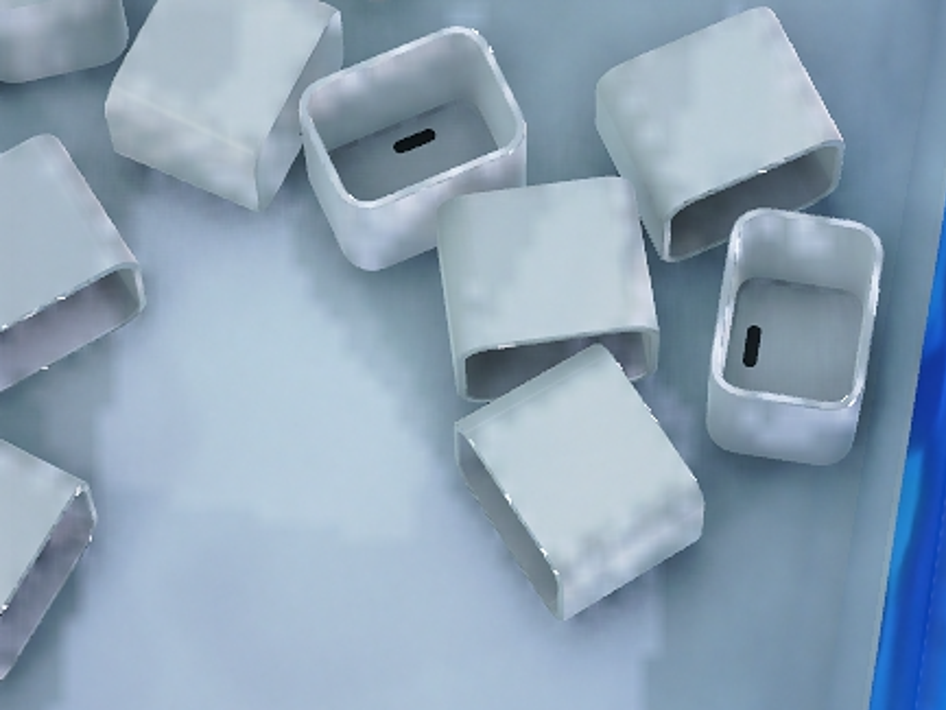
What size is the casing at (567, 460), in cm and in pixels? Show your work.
Physical size ≈ 4.2 cm
Edges: (521, 384), (637, 574)
Size in pixels = √((637 − 521)² + (574 − 384)²) = 223 px
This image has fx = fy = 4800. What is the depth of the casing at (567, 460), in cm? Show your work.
Distance = focal length × physical size ÷ size in pixels = 4800 × 4.2 ÷ 223 = 90.4 cm
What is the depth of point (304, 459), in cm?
92.1
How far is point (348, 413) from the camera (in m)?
0.924
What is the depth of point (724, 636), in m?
0.910
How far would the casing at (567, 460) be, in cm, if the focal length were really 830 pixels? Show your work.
Distance = focal length × physical size ÷ size in pixels = 830 × 4.2 ÷ 223 = 15.6 cm
